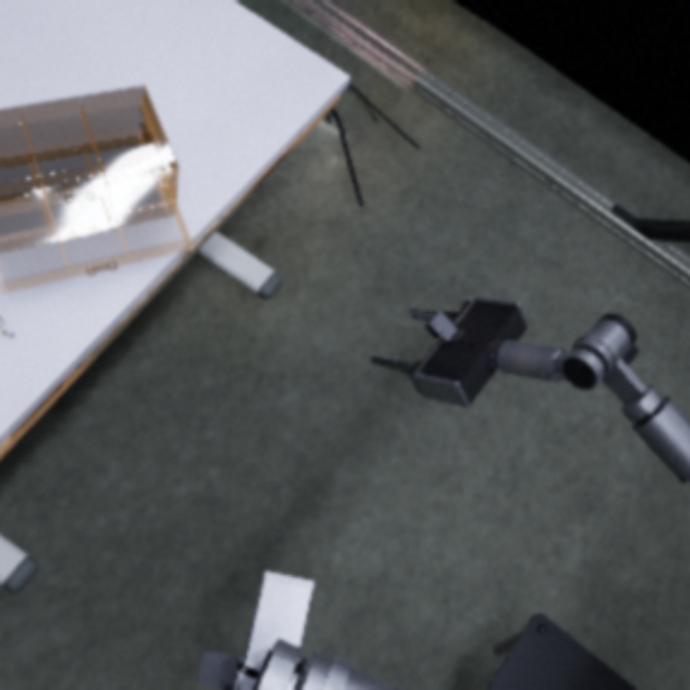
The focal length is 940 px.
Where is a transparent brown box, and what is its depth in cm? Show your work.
Location: (113, 142)
Endpoints: (54, 100), (91, 277)
Size in the image = sqrt((91 - 54)^2 + (277 - 100)^2) = 181 px
Actual size ≈ 22.4 cm
Depth = focal length * actual size / size in the image = 940 * 22.4 / 181 = 116.3 cm
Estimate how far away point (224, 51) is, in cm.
135.8
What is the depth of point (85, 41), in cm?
131.3
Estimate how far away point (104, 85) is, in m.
1.286
